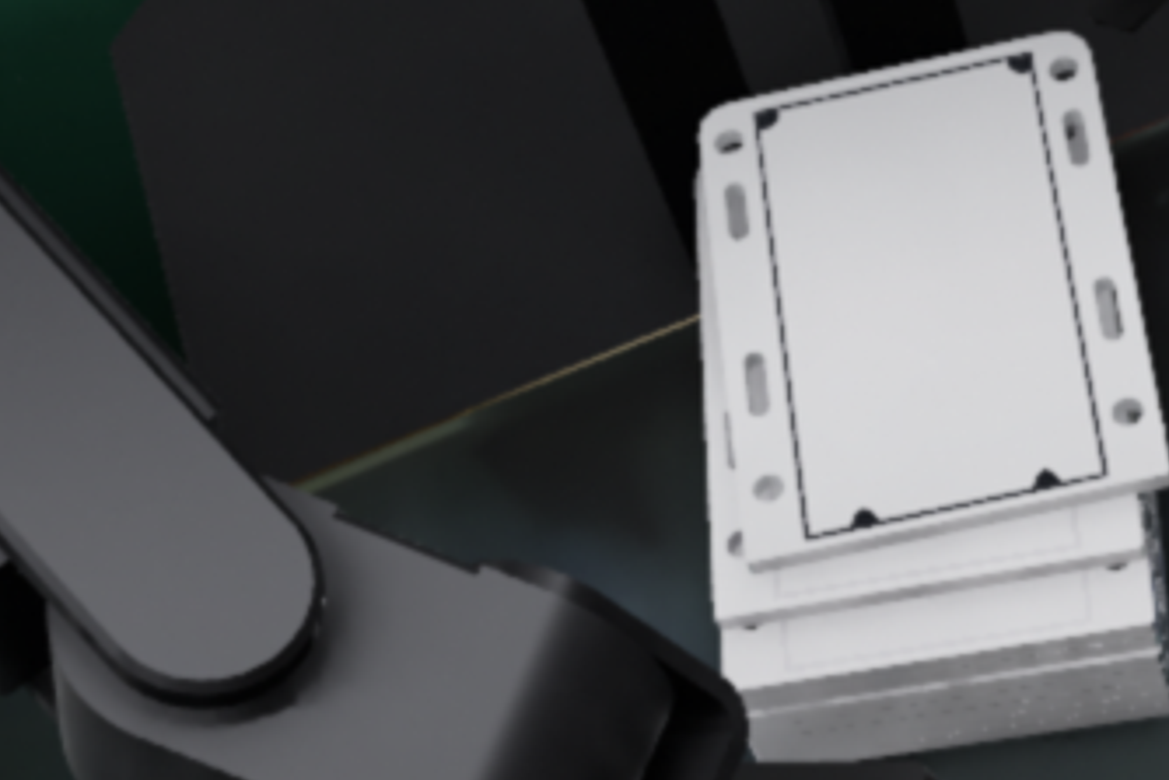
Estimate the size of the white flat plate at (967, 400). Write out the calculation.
Actual size: about 10.5 cm
Edge pixels: (721, 338), (1129, 259)
Apparent size = sqrt((1129 - 721)^2 + (338 - 259)^2) = 416 px
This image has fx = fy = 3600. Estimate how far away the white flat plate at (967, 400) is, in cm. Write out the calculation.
Distance from the camera = focal length * actual size / apparent size = 3600 * 10.5 / 416 = 90.9 cm
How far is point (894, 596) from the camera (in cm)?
86.3
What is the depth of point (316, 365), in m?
1.618
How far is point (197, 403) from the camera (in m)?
0.685
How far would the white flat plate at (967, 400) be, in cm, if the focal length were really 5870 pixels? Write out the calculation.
Distance from the camera = focal length * actual size / apparent size = 5870 * 10.5 / 416 = 148.2 cm
